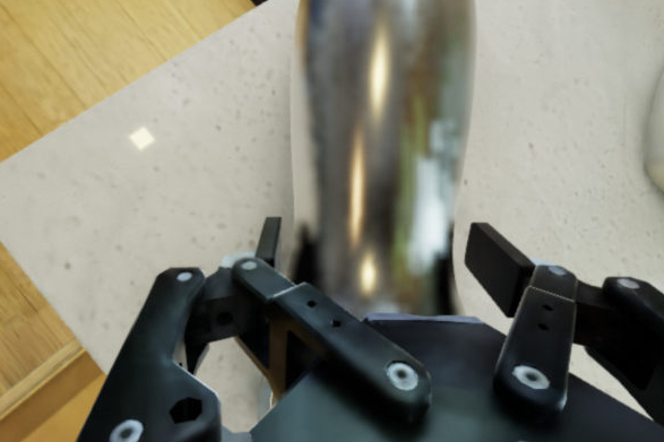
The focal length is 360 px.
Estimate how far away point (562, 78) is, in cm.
24.9
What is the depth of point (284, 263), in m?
0.188
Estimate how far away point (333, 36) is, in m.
0.139
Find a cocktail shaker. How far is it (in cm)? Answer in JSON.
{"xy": [407, 50], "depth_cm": 13.0}
